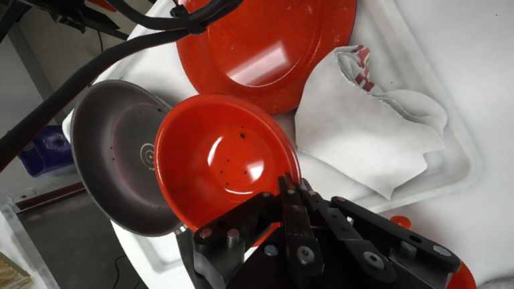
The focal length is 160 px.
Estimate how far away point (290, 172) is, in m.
0.155
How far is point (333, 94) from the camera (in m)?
0.185
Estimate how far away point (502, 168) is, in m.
0.205
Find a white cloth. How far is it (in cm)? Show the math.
Position in the image: (382, 133)
Opposite edges: (307, 79), (424, 170)
Size in pixels = sqrt((424 - 307)^2 + (170 - 79)^2) = 148 px
True size ≈ 19.1 cm
Depth = focal length * true size / size in pixels = 160 * 19.1 / 148 = 20.6 cm
